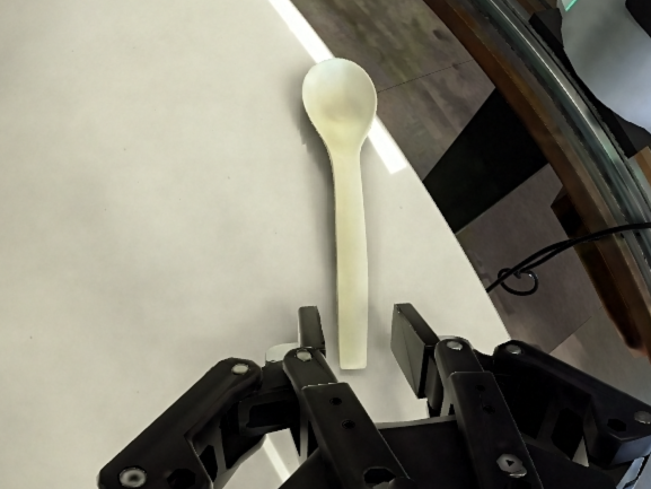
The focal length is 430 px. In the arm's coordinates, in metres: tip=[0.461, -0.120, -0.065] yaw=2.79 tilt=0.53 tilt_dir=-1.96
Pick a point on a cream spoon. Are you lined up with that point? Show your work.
Cream spoon: at (335, 105)
Going straight down, the gripper lands at: (351, 326)
Gap right in the picture ≈ 0.000 m
Gap up in the picture ≈ 0.107 m
Picture right, in the arm's axes = (cos(yaw), sin(yaw)) = (cos(2.79), sin(2.79)) = (-0.939, 0.344)
Picture up, in the arm's axes = (-sin(yaw), cos(yaw)) = (-0.344, -0.939)
Move = gap right × picture right + gap up × picture up = 0.000 × (-0.939, 0.344) + 0.107 × (-0.344, -0.939) = (-0.037, -0.100) m
Target = tip + move = (0.461, -0.120) + (-0.037, -0.100) = (0.424, -0.220) m
Length of the move = √((-0.037)² + (-0.100)²) = 0.107 m
Lined up (within 0.02 m)? 0.107 ≥ 0.02, so no
